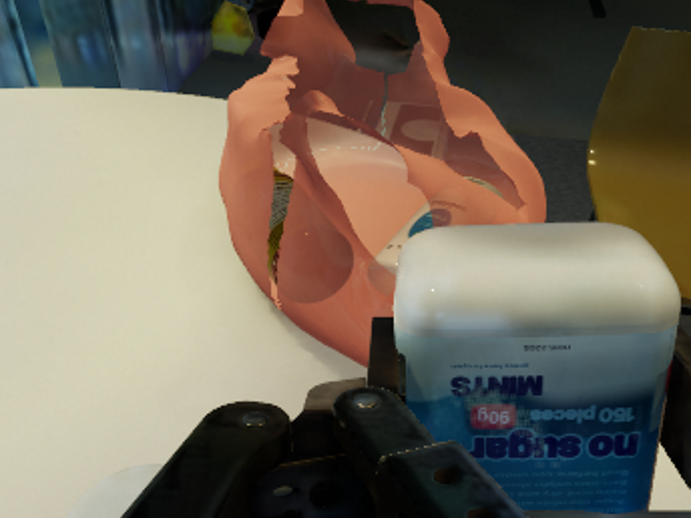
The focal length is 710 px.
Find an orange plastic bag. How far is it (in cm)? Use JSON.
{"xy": [338, 215], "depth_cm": 29.8}
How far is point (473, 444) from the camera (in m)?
0.149
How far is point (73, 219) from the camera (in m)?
0.490
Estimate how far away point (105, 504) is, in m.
0.200
